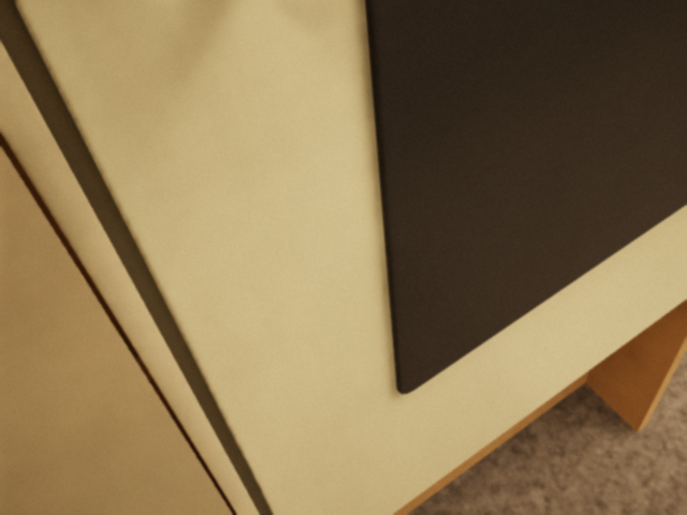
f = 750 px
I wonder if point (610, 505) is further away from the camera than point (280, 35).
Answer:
Yes
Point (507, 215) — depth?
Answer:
21.4 cm
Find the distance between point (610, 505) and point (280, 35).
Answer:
49.7 cm
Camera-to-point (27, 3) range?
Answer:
10.1 cm
